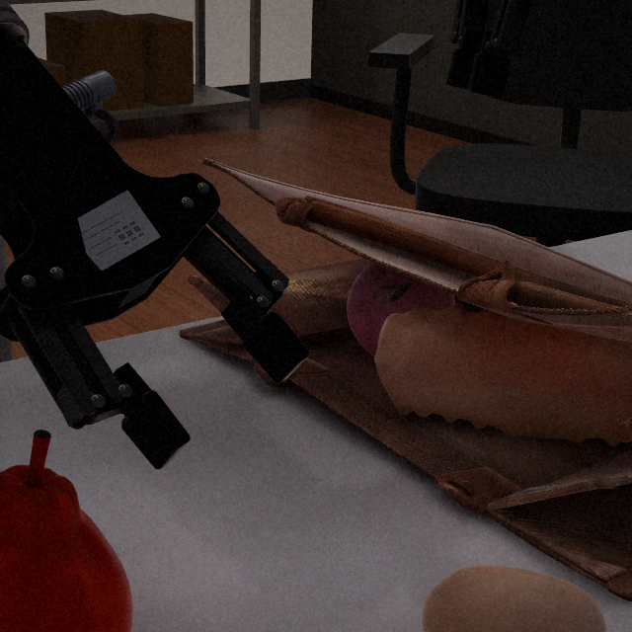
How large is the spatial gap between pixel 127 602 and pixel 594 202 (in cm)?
181.6

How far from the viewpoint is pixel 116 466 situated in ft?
2.112

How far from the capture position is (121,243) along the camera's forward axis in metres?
0.432

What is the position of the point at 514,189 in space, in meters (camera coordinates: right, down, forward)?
(0.340, -0.217, 2.246)

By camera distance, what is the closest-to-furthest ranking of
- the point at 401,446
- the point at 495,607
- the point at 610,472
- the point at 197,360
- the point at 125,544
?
the point at 495,607 → the point at 125,544 → the point at 610,472 → the point at 401,446 → the point at 197,360

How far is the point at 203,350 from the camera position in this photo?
793mm

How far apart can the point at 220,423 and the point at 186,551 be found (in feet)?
0.439

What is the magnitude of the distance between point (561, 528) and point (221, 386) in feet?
0.765

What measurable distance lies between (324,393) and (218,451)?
0.074m

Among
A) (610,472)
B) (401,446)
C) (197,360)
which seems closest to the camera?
(610,472)

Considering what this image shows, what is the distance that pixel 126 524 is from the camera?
0.589 metres

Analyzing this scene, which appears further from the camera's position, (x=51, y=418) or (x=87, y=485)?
(x=51, y=418)

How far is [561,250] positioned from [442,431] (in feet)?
1.206

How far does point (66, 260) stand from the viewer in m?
0.419

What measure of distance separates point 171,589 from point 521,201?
1.701 metres

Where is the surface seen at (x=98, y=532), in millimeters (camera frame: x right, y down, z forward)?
(-76, 76, 461)

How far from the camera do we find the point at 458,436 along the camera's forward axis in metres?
0.675

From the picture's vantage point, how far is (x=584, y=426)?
672 mm

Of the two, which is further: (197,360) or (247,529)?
(197,360)

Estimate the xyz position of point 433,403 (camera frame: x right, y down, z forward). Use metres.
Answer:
(0.061, 0.045, 0.680)

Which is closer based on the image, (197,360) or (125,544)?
(125,544)

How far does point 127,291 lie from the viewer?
43.4cm

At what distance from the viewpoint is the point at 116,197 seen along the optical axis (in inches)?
17.35
